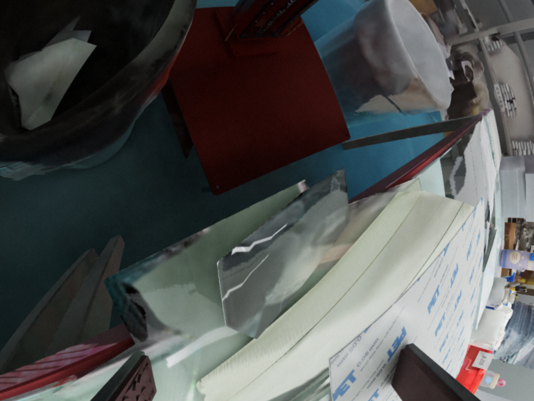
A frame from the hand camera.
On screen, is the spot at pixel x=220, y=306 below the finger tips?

No.

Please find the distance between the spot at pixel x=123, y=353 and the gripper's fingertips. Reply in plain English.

About 7.1 cm straight-line.

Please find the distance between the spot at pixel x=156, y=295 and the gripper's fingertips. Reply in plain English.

About 6.2 cm straight-line.

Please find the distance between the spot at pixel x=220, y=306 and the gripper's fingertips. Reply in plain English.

About 4.8 cm straight-line.

